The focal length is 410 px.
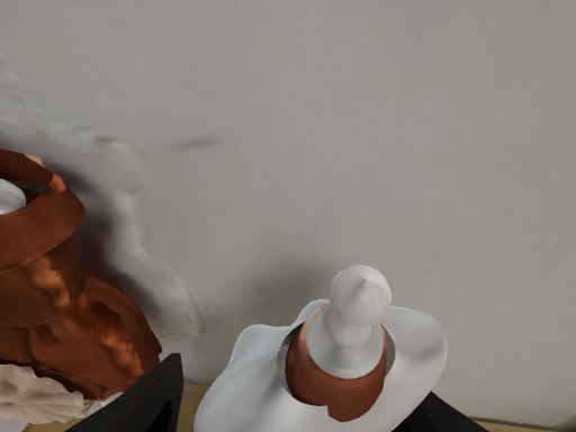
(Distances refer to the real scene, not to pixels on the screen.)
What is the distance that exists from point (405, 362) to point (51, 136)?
14.5 cm

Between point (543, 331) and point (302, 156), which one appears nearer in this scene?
point (302, 156)

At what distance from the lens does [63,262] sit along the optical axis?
0.500ft

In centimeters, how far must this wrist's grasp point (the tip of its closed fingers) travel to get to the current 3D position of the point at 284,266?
6.1

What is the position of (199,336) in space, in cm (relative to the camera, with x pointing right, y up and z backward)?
(-5.7, -7.7, -26.6)

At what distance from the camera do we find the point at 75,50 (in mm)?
126

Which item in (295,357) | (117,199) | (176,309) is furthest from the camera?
(176,309)

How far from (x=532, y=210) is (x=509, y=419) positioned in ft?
0.735

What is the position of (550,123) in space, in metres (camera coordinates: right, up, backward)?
(0.078, 0.028, -0.124)

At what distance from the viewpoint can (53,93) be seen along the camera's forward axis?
0.139 m

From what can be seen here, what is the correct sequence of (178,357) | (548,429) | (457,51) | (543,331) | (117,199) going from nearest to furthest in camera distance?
1. (457,51)
2. (178,357)
3. (117,199)
4. (543,331)
5. (548,429)

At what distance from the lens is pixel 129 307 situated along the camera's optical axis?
19.5cm

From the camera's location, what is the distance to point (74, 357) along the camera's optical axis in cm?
17.9

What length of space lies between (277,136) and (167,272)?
0.358 ft

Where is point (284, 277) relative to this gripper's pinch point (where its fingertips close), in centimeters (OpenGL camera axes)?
(0.1, 2.2, -6.1)

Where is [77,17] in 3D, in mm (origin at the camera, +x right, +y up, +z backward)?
(-60, 57, -118)

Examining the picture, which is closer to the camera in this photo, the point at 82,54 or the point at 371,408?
the point at 371,408

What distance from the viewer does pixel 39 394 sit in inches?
7.51

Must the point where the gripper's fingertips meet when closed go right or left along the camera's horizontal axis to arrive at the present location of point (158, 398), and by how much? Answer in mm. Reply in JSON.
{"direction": "left", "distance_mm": 34}

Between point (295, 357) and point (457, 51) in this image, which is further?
point (457, 51)

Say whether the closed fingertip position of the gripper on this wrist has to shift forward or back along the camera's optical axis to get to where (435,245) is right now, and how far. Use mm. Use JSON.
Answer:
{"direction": "forward", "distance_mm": 30}

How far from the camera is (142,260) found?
0.208 meters

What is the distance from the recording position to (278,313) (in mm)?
230

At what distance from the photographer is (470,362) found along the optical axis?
0.244 metres

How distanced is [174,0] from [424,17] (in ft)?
0.217

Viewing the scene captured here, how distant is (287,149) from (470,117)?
2.32 inches

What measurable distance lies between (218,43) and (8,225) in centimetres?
8.2
